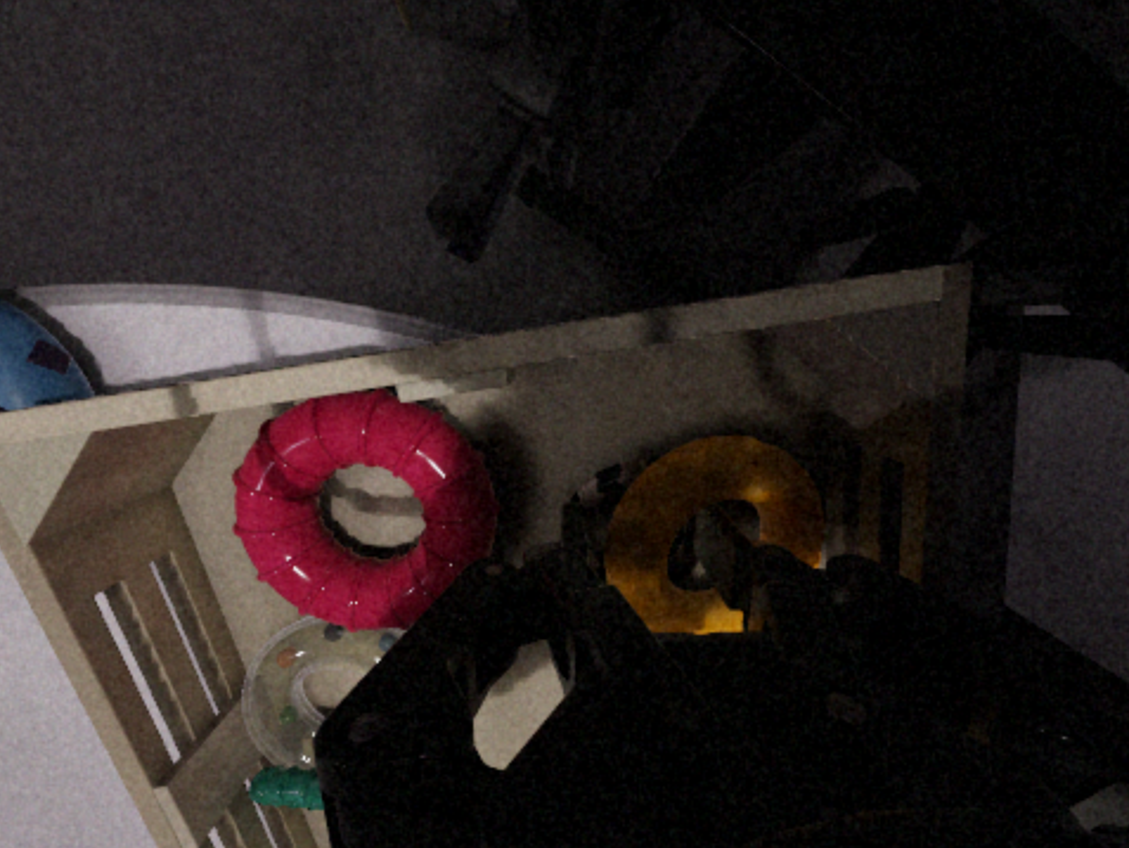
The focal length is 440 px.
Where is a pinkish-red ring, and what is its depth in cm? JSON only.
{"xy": [301, 562], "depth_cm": 16.0}
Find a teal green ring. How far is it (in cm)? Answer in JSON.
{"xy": [268, 787], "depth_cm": 17.1}
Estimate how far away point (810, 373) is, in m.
0.170
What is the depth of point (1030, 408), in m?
1.264
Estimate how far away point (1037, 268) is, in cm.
16.0
